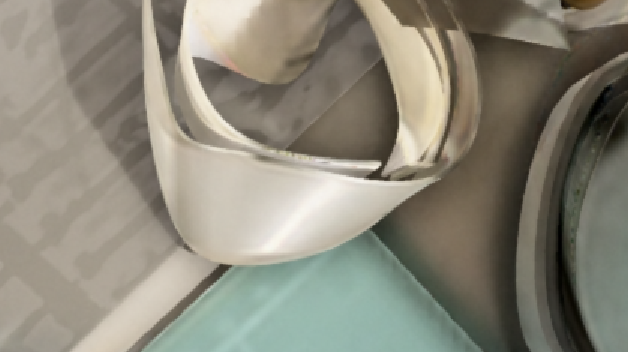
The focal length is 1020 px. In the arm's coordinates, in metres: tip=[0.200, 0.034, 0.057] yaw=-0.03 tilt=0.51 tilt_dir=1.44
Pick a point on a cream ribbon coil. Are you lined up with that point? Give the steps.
Cream ribbon coil: pixel (263, 35)
Spot straight below the gripper: (201, 201)
Error right in the image ≈ 0.013 m
Error up in the image ≈ 0.032 m
Image right, in the arm's axes = (cos(yaw), sin(yaw)) = (cos(-0.03), sin(-0.03)) = (1.000, -0.030)
Image up, in the arm's axes = (-sin(yaw), cos(yaw)) = (0.030, 1.000)
Move = error right × image right + error up × image up = 0.013 × (1.000, -0.030) + 0.032 × (0.030, 1.000) = (0.014, 0.032) m
New position = tip + move = (0.200, 0.034) + (0.014, 0.032) = (0.214, 0.066) m
Distance to move = √(0.014² + 0.032²) = 0.035 m
Lined up (within 0.02 m)? 0.035 ≥ 0.02, so no
